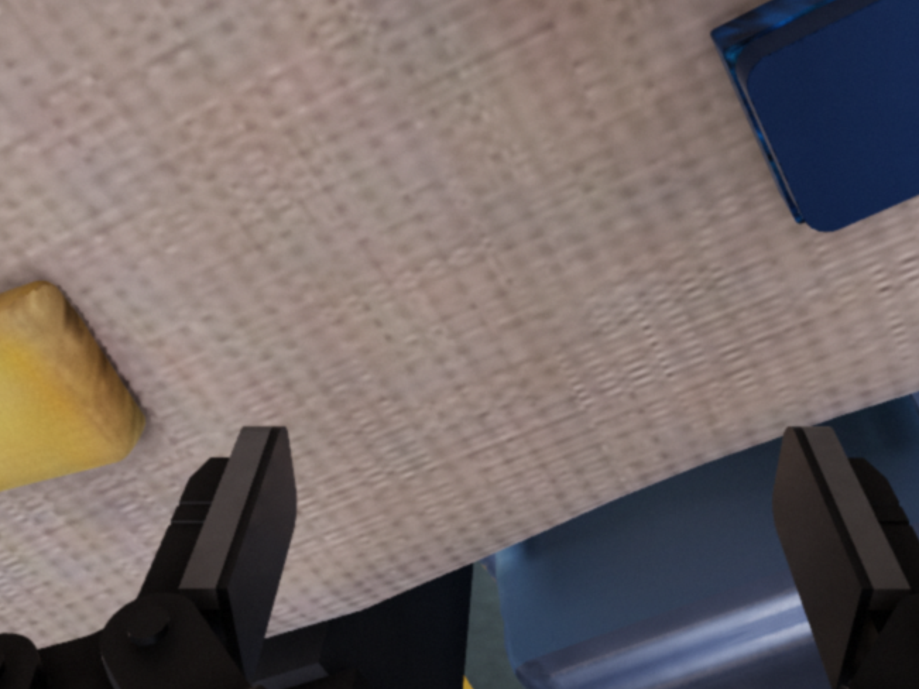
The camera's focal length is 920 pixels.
- With depth held fixed, what translation aligns the gripper with the blue box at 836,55, in mm?
= 85 right / 38 up
- With depth held fixed, what translation aligns the gripper with the point at 760,133, in mm?
= 72 right / 9 up
- Ignoring left-right and up-down, how far ahead of the fingers along the tool axis is the blue box, in mm? Number only.
= 115
- What's the forward offset of the point at 760,133 from the fingertips along the tool axis, in mm? Number only.
= 131
